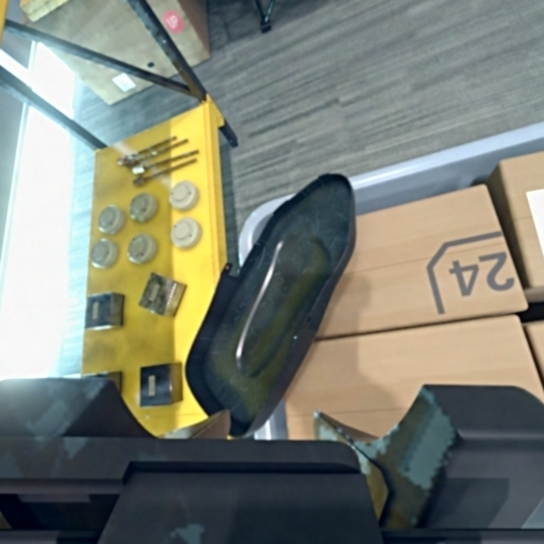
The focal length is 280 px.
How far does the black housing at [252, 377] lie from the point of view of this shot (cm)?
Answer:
33.8
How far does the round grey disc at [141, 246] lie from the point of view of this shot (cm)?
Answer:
84.7
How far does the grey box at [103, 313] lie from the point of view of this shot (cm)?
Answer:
82.3
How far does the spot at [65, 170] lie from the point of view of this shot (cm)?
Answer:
150.9
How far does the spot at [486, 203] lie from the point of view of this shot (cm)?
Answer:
29.1
